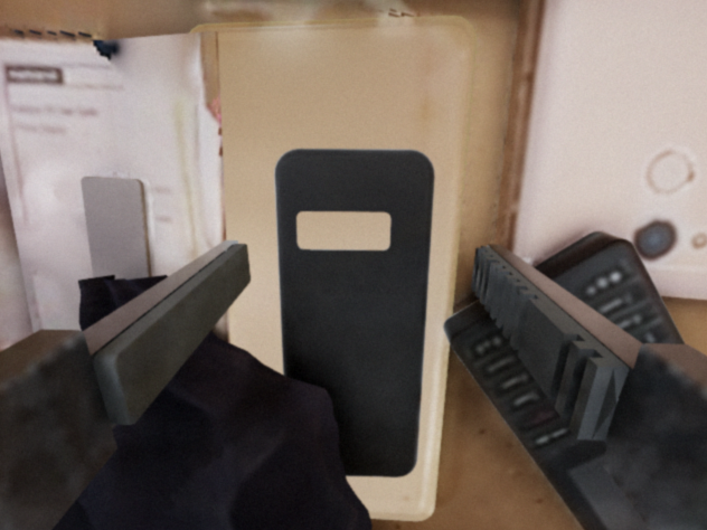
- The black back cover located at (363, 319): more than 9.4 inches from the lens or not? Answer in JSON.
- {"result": false}
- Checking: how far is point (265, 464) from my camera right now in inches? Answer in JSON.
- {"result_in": 3.7}
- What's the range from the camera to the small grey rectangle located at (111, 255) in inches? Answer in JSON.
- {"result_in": 4.5}
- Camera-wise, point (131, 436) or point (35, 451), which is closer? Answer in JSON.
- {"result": "point (35, 451)"}
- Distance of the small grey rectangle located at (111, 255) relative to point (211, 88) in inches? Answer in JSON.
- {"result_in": 2.5}
